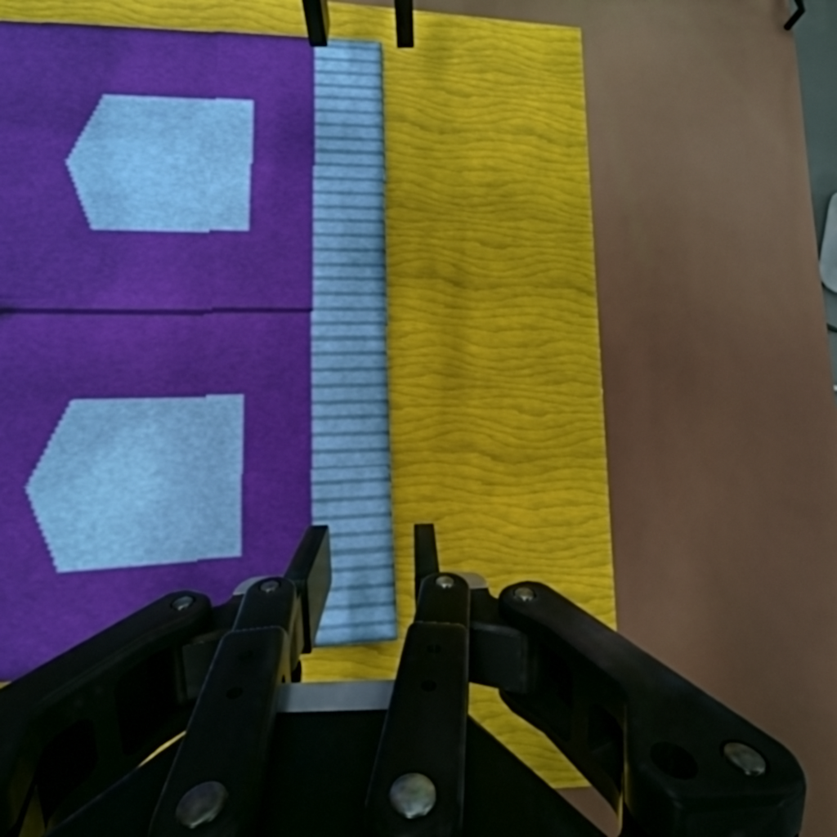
(1) Gripper-to-point at (323,420) alignment offset, please.
Solution: left: 2.4 centimetres / up: 3.7 centimetres
(2) From the jaws, how far left or right is the point at (146,287)?
Solution: left: 9.9 centimetres
(3) What is the depth gap between the gripper fingertips and the point at (323,420), along the approach direction only?
Solution: about 4.8 centimetres
(4) Is the point at (830,400) at a distance of less than 20 centimetres from the tips of the gripper fingers?
Solution: nope
